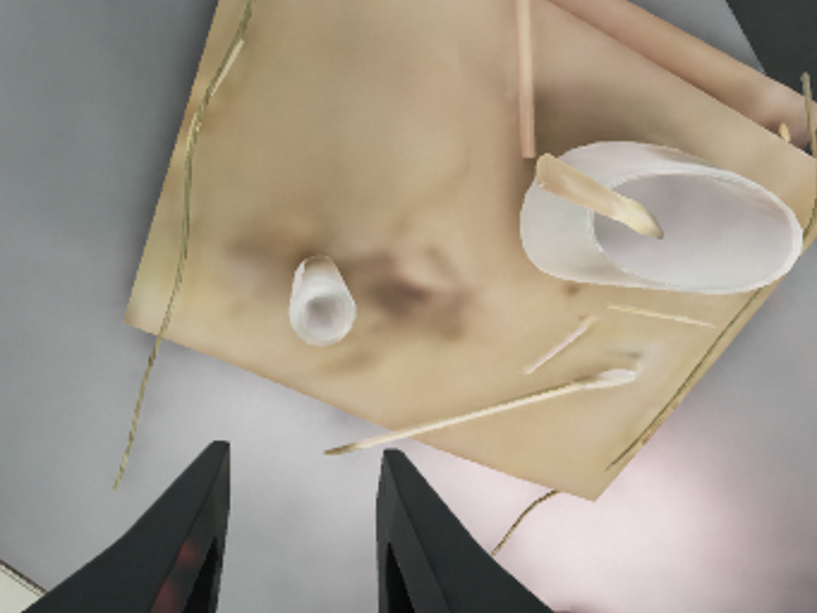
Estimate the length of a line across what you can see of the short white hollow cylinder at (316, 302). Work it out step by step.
True span ~ 1.5 cm
Opposite edges: (290, 316), (347, 288)
Apparent span = sqrt((347 - 290)**2 + (316 - 288)**2) = 64 px
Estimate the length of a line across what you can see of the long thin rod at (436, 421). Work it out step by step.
True span ~ 10.0 cm
Opposite edges: (323, 450), (636, 371)
Apparent span = sqrt((636 - 323)**2 + (450 - 371)**2) = 323 px
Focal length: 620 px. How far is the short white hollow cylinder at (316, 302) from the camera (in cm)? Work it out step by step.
Depth = focal length * true span / apparent span = 620 * 1.5 / 64 = 14.5 cm
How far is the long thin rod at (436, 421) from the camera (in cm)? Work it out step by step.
Depth = focal length * true span / apparent span = 620 * 10.0 / 323 = 19.2 cm
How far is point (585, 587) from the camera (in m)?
0.247
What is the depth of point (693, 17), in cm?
16.4
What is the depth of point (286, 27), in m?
0.152
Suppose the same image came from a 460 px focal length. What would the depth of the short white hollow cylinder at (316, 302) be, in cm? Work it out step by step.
Depth = focal length * true span / apparent span = 460 * 1.5 / 64 = 10.8 cm
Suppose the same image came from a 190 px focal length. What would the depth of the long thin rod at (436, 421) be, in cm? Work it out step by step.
Depth = focal length * true span / apparent span = 190 * 10.0 / 323 = 5.9 cm
